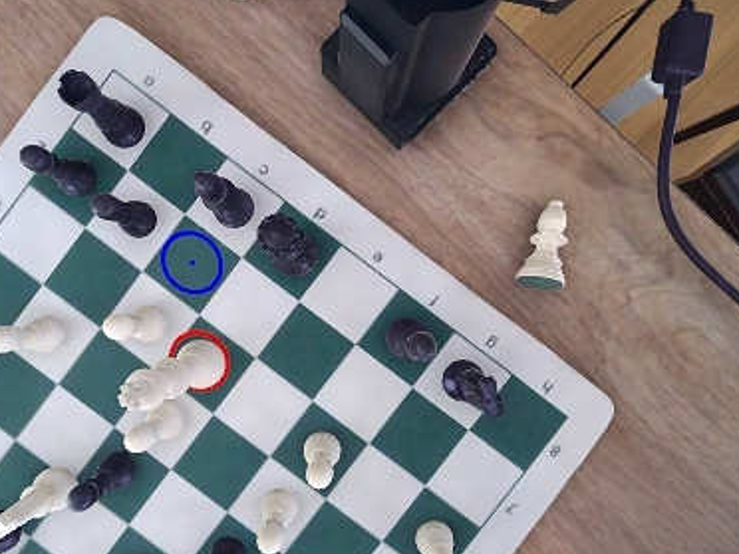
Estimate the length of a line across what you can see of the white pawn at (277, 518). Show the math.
True size ~ 3.1 cm
Edges: (273, 553), (282, 488)
Apparent size = sqrt((282 - 273)**2 + (553 - 488)**2) = 66 px
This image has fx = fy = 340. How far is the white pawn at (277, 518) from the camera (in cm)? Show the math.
Distance = focal length * true size / apparent size = 340 * 3.1 / 66 = 16.0 cm
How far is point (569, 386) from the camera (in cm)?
18.6
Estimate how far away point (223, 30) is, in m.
0.19
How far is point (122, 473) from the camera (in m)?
0.18
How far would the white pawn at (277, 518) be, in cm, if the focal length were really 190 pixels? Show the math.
Distance = focal length * true size / apparent size = 190 * 3.1 / 66 = 8.9 cm
